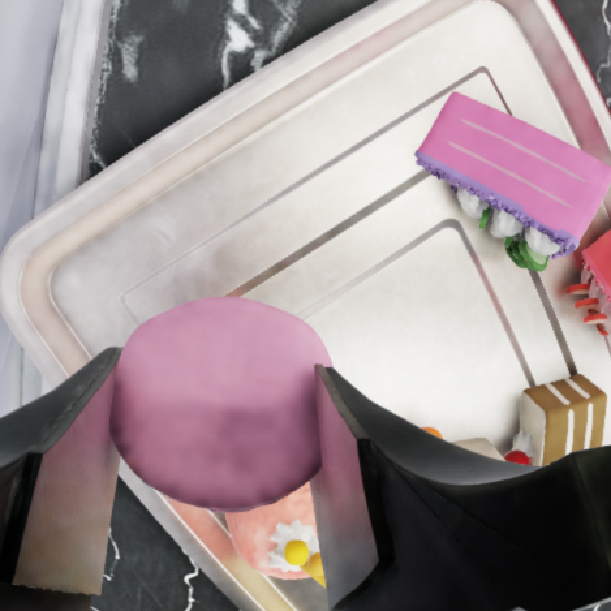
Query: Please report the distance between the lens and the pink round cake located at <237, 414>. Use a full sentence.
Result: The distance from the camera to the pink round cake located at <237, 414> comes out to 12.7 cm.
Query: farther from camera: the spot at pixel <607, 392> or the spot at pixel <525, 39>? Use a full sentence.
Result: Of the spot at pixel <607, 392> and the spot at pixel <525, 39>, the more distant from the viewpoint is the spot at pixel <607, 392>.
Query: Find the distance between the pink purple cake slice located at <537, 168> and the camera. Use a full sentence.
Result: The depth of the pink purple cake slice located at <537, 168> is 18.3 cm.
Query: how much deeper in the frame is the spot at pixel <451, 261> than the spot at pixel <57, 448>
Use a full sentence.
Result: The depth of the spot at pixel <451, 261> minus the depth of the spot at pixel <57, 448> comes out to 14.0 cm.
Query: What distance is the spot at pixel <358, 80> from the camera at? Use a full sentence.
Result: The depth of the spot at pixel <358, 80> is 19.7 cm.
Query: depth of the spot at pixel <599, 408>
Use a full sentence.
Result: Along the camera's viewing axis, the spot at pixel <599, 408> is 22.0 cm out.
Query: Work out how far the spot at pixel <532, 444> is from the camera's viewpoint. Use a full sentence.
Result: The depth at the spot at pixel <532, 444> is 23.2 cm.
